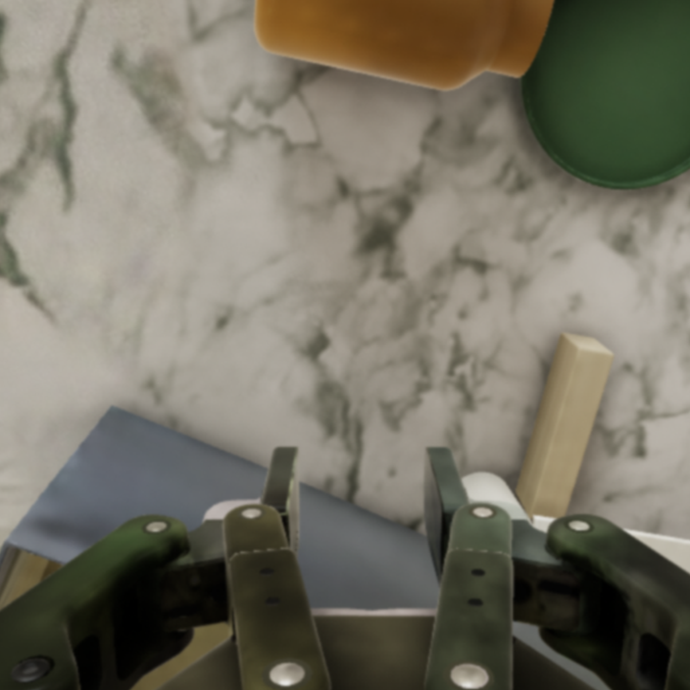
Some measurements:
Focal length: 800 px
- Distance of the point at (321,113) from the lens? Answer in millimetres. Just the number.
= 309
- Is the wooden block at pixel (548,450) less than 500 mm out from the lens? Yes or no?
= Yes
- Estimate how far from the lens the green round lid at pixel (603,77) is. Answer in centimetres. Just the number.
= 30.8
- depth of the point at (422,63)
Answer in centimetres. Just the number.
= 25.6
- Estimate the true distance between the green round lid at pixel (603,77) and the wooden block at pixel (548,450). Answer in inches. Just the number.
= 5.8
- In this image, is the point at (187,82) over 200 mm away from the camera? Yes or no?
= Yes
